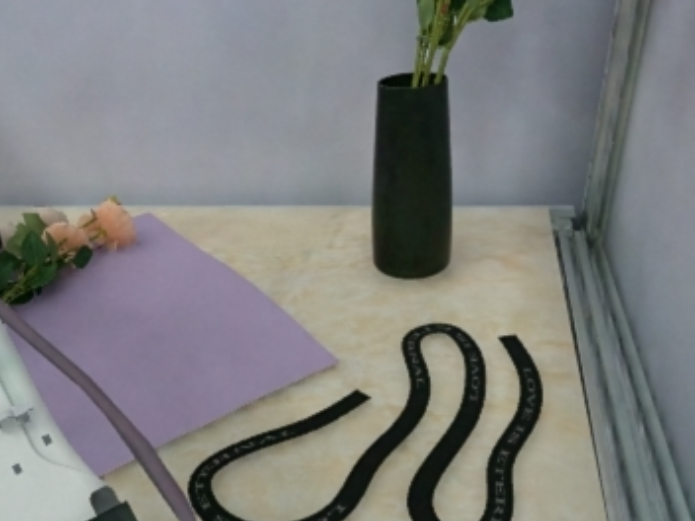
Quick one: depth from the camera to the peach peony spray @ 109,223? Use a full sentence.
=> The range from the camera to the peach peony spray @ 109,223 is 33.5 inches.
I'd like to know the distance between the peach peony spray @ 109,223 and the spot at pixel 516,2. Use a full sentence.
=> The direct distance between the peach peony spray @ 109,223 and the spot at pixel 516,2 works out to 23.2 inches.
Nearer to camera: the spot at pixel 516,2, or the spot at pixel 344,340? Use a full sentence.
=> When the spot at pixel 516,2 and the spot at pixel 344,340 are compared by distance to the camera, the closer is the spot at pixel 344,340.
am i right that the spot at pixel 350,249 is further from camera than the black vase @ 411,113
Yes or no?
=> Yes
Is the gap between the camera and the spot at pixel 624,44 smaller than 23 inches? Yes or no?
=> No
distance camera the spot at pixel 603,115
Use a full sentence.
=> In camera coordinates, the spot at pixel 603,115 has a depth of 32.9 inches.
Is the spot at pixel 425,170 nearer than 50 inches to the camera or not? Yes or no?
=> Yes
